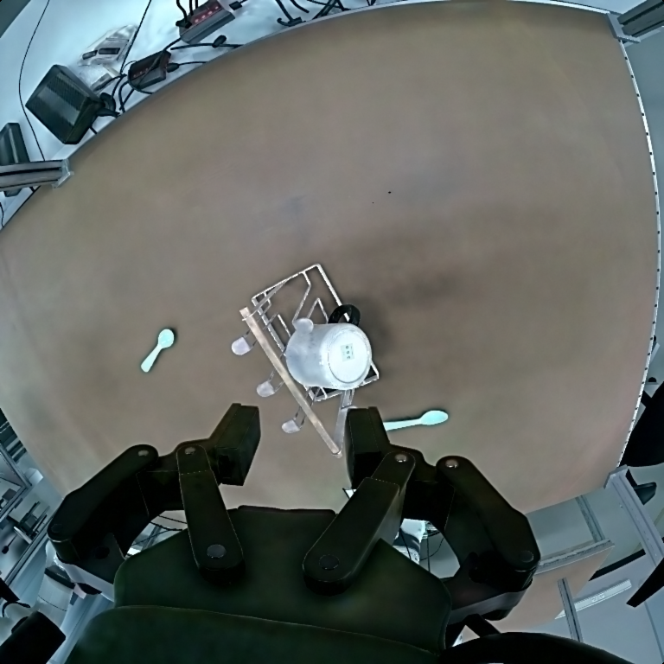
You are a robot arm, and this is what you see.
Input: the depth at the white cup rack near (308, 327)?
Output: 381mm.
Input: Judging from the image, how far is the bag near (118, 47) from the white cup rack near (308, 327)?
Output: 702mm.
Input: Work out how far the blue spoon near (435, 418) is from the camera's viewpoint.
Output: 594mm.
